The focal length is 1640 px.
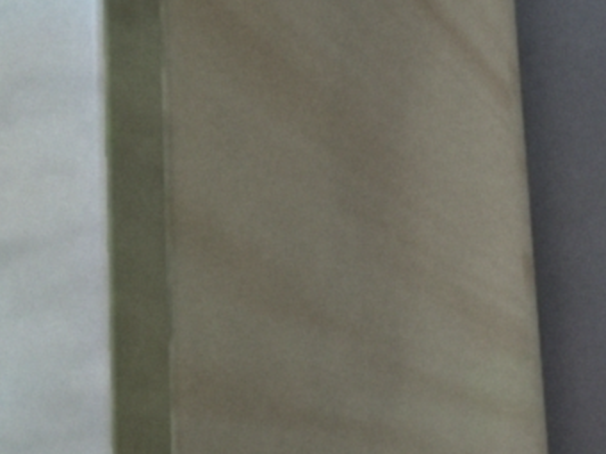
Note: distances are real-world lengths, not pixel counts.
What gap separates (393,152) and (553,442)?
118 millimetres

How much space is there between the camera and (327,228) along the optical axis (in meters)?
0.19

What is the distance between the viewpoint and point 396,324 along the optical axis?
8.59 inches

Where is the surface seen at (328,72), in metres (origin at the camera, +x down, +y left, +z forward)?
(-0.019, -0.003, 0.198)

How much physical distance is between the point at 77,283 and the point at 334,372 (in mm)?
62

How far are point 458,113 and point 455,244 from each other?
0.03 metres

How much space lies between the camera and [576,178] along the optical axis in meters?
0.33

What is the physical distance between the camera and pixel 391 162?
22.4 centimetres

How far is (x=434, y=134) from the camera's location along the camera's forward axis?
0.25 meters

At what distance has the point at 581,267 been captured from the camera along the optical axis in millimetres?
328

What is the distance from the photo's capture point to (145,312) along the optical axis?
137 millimetres

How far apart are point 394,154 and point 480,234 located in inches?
2.26

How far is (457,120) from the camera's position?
270 millimetres

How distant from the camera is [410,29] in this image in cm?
24.3

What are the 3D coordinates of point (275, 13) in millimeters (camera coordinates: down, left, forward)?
(-24, 3, 179)

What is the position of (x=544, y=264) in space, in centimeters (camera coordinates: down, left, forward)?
(0.7, -4.8, 33.0)
